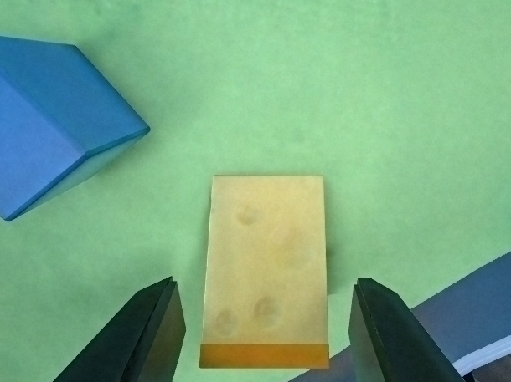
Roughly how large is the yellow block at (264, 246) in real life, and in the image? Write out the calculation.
Real size: about 5.5 cm
Edge pixels: (264, 174), (264, 368)
Size in the image = 368 - 174 = 194 px
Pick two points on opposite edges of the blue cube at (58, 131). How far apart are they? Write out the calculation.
Real size: about 3.9 cm
Edge pixels: (58, 42), (58, 195)
Size in the image = 195 - 42 = 153 px
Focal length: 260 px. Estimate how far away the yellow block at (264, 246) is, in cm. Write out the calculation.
Depth = focal length * real size / size in the image = 260 * 5.5 / 194 = 7.4 cm
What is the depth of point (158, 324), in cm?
6.5
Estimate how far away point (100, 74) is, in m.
0.075
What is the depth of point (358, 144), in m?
0.084
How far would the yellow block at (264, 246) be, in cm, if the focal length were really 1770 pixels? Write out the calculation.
Depth = focal length * real size / size in the image = 1770 * 5.5 / 194 = 50.2 cm
